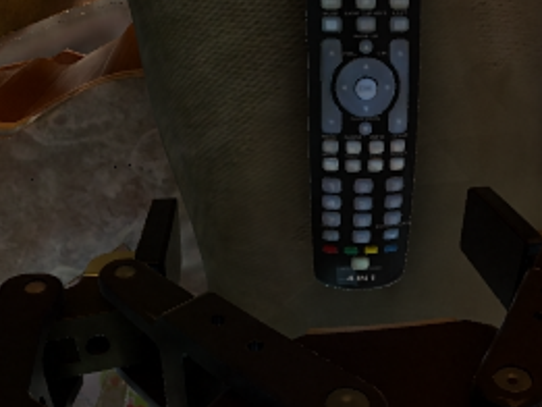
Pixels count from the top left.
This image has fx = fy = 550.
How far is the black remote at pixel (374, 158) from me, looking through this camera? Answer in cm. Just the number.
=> 23.7
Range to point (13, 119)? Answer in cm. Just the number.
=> 44.3
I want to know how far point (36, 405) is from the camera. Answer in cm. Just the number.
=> 7.5
